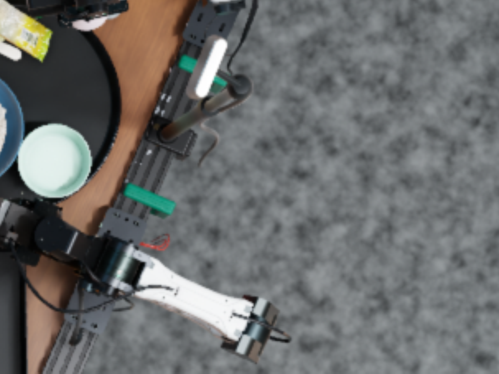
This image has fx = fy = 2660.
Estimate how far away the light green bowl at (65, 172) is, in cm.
434.9
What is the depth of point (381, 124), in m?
5.18
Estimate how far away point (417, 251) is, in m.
5.16
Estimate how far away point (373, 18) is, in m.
5.20
